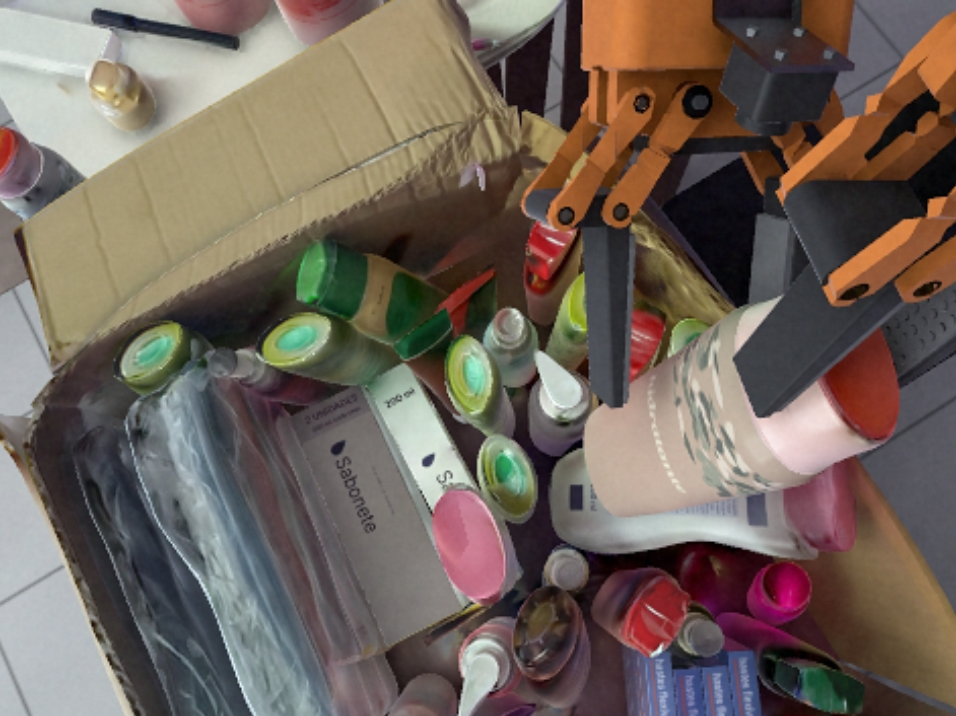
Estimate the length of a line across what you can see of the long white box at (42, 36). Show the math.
Real size ≈ 5.0 cm
Edges: (36, 68), (47, 16)
Apparent size = sqrt((47 - 36)^2 + (68 - 16)^2) = 53 px
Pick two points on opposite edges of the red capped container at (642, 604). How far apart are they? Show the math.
Real size ≈ 4.9 cm
Edges: (619, 640), (664, 572)
Apparent size = sqrt((664 - 619)^2 + (640 - 572)^2) = 82 px
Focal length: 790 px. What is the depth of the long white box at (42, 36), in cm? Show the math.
Distance = focal length * real size / apparent size = 790 * 5.0 / 53 = 74.5 cm
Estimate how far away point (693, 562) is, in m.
0.62
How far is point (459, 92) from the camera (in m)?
0.50
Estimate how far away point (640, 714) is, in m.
0.52
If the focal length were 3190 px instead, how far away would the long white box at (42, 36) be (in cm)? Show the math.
Distance = focal length * real size / apparent size = 3190 * 5.0 / 53 = 300.9 cm
